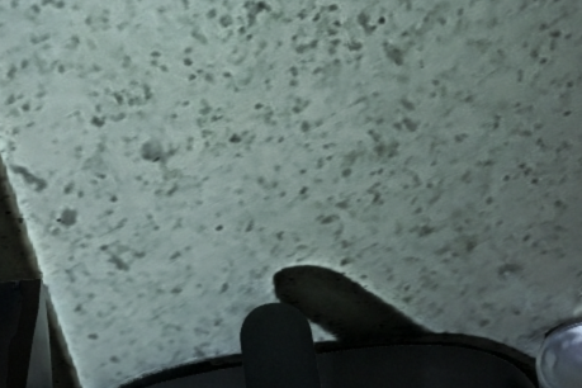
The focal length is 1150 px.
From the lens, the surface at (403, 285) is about 56.5 cm away.
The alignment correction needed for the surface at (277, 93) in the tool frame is 2.8 cm to the right and 5.3 cm down.
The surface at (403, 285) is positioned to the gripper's right.
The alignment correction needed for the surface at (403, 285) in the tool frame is 10.1 cm to the right and 16.9 cm down.
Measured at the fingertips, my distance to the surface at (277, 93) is 30.7 cm.
